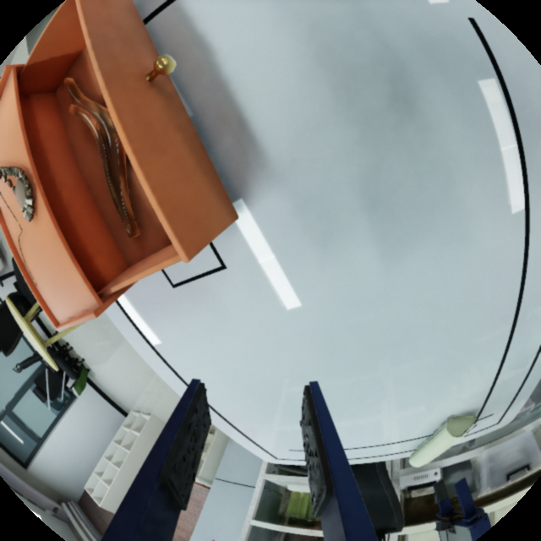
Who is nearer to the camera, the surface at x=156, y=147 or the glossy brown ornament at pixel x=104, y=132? the surface at x=156, y=147
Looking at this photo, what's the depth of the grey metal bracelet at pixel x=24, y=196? 9.5 centimeters
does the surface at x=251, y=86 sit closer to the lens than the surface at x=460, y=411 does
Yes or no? yes
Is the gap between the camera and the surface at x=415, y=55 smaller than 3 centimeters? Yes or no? no
